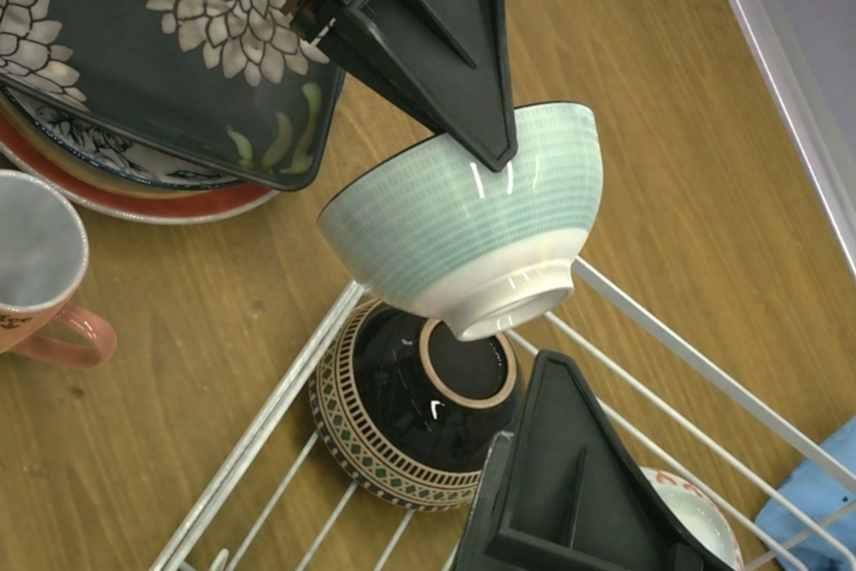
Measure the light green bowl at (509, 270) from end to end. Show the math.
Physical span ≈ 9.9 cm
Edges: (357, 283), (602, 174)
Span in pixels = √((602 - 357)² + (283 - 174)²) = 268 px
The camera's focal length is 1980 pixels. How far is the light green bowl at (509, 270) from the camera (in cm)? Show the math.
Distance = focal length × physical span / span in pixels = 1980 × 9.9 / 268 = 73.1 cm
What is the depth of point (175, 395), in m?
0.97
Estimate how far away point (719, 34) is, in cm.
124.5
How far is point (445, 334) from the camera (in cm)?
95.7
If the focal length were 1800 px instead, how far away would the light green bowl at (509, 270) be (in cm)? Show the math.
Distance = focal length × physical span / span in pixels = 1800 × 9.9 / 268 = 66.5 cm
